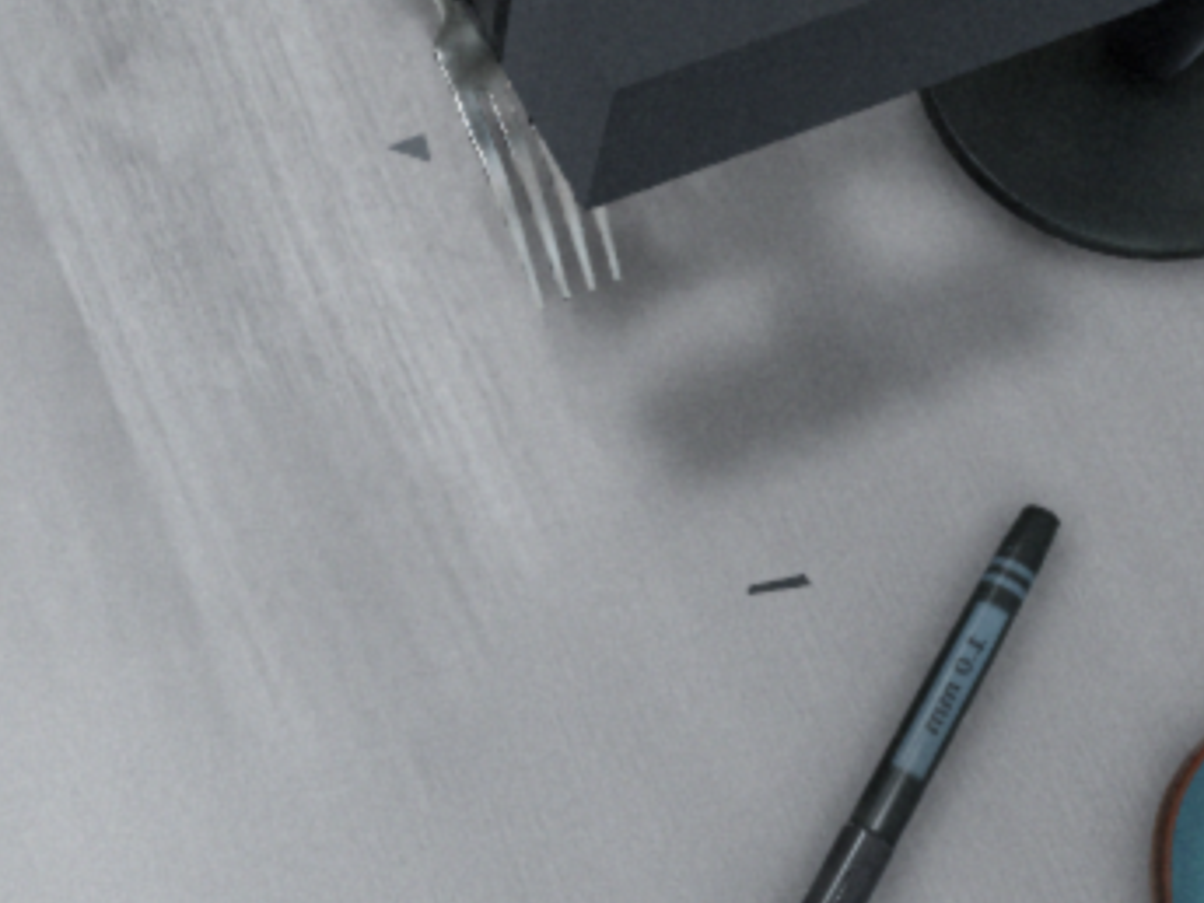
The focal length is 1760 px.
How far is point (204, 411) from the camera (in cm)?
41.9
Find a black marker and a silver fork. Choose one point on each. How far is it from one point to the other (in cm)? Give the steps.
Black marker: pixel (897, 775), depth ≈ 39.2 cm
Silver fork: pixel (463, 64), depth ≈ 36.4 cm
Offset across the image ≈ 18.0 cm
Depth offset = 39.2 - 36.4 = 2.8 cm
Total distance = √(offset across the image² + depth offset²) = √(18.0² + 2.8²) = 18.2 cm
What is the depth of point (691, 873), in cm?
39.7
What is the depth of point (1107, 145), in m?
0.432
